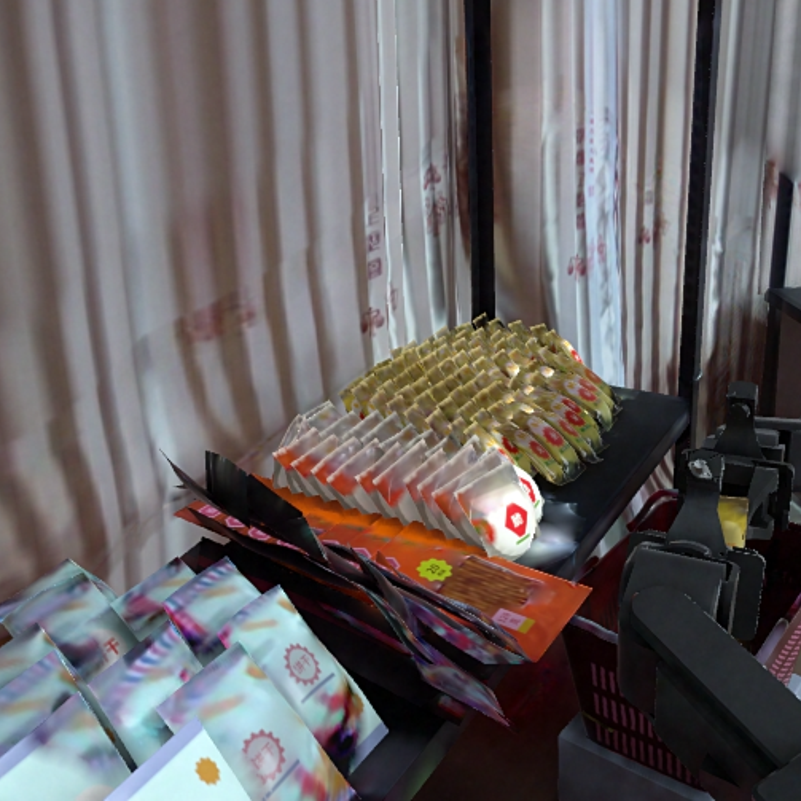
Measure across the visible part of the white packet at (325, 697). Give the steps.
Physical size ≈ 15.5 cm
Opposite edges: (243, 607), (372, 748)
Size in the image = √((372 - 243)² + (748 - 607)²) = 191 px
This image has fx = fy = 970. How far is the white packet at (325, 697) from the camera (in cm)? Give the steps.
Distance = focal length × physical size / size in the image = 970 × 15.5 / 191 = 78.7 cm
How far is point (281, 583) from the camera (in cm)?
96.1
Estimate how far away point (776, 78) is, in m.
1.78
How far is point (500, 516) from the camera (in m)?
1.03
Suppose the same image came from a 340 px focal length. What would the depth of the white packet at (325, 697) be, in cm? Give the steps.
Distance = focal length × physical size / size in the image = 340 × 15.5 / 191 = 27.6 cm
